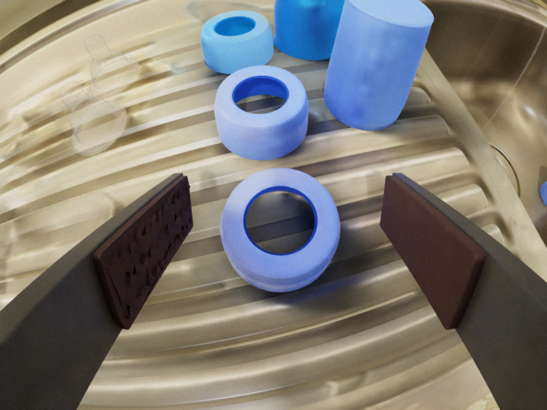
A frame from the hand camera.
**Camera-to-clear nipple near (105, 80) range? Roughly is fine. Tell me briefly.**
Depth: 0.14 m.

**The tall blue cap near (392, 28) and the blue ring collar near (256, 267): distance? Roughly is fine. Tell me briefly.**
That's roughly 0.09 m.

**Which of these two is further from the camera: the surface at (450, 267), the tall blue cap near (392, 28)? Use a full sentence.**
The tall blue cap near (392, 28) is the more distant one.

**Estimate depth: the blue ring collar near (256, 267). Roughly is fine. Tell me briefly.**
It's about 0.09 m away.

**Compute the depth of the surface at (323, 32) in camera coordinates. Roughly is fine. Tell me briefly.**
The camera is 0.14 m from the surface at (323, 32).

